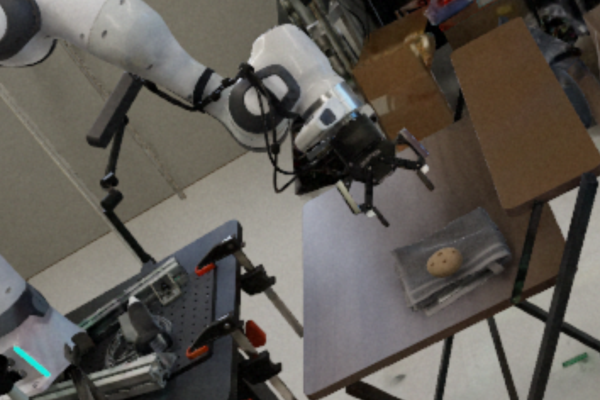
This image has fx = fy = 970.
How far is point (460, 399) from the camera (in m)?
2.416
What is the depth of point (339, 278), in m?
1.669
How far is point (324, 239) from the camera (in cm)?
180.5
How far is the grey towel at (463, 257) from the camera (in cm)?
155.2
